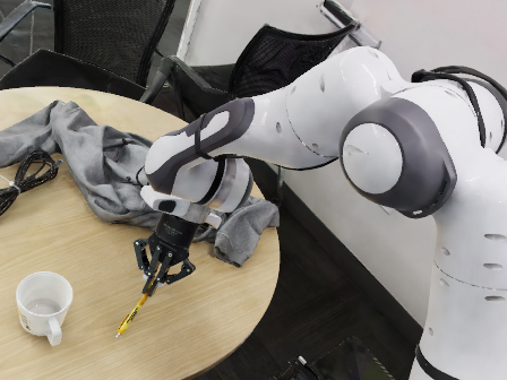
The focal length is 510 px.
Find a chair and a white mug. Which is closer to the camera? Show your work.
Chair: pixel (132, 1), depth ≈ 188.6 cm
White mug: pixel (40, 290), depth ≈ 95.3 cm
Compare the depths: 95.3 < 188.6
Closer: white mug
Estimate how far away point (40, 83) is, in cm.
182.9
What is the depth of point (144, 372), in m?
0.962
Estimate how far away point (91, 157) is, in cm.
118.2
